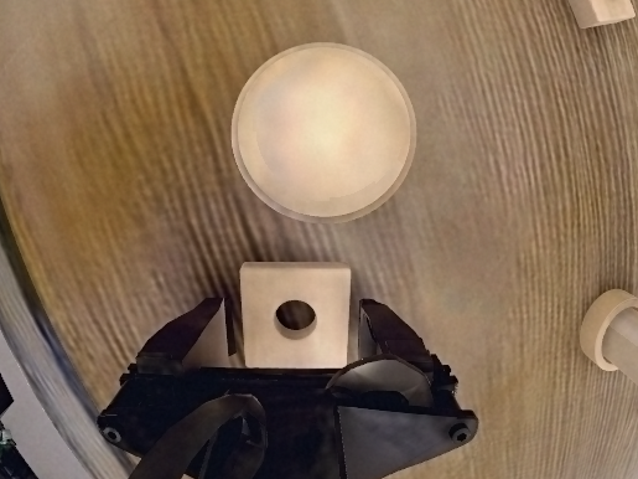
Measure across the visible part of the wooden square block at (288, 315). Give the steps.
True span ~ 4.3 cm
Edge pixels: (241, 315), (349, 315)
Span in the image = 349 - 241 = 108 px
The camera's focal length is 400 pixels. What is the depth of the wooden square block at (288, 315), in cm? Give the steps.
Depth = focal length * true span / span in the image = 400 * 4.3 / 108 = 15.9 cm
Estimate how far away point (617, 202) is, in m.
0.149
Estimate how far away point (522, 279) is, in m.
0.161
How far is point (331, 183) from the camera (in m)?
0.078
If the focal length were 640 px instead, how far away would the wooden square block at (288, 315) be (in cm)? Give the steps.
Depth = focal length * true span / span in the image = 640 * 4.3 / 108 = 25.5 cm
